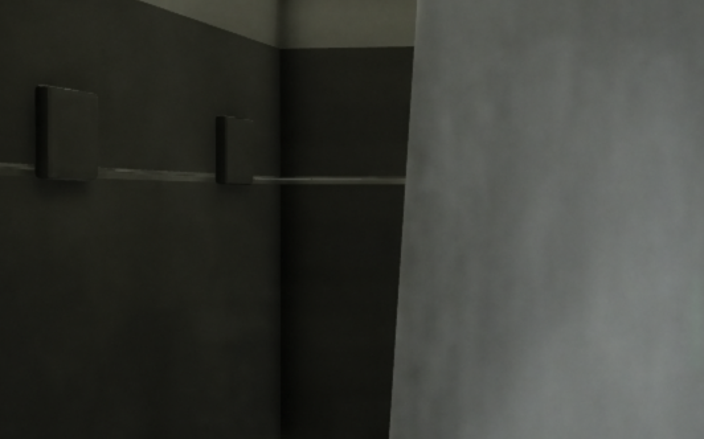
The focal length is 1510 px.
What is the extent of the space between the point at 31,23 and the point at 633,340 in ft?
0.50

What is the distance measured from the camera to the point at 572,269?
14.7cm

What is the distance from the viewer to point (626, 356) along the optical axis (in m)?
0.14

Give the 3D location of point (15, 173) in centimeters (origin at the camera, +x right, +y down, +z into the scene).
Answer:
(-5.8, -0.8, 26.4)

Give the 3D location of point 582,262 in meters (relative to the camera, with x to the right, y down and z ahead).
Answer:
(0.023, 0.004, 0.146)

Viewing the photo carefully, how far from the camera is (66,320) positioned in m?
0.28

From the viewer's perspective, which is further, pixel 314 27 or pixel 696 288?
pixel 314 27

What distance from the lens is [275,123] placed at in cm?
40.6

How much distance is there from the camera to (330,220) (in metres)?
0.41

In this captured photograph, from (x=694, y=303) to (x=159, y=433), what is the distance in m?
0.20

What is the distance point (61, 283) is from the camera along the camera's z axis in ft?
0.91

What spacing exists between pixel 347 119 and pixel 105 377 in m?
0.13

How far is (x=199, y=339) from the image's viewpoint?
0.35 m

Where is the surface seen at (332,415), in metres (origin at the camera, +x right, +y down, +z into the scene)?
(-0.005, 0.053, 0.408)

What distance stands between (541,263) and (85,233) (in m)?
0.15

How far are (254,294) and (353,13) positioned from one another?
8.0 centimetres

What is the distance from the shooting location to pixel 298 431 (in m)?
0.41

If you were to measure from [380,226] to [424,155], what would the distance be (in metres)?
0.24

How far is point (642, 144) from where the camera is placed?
0.14m
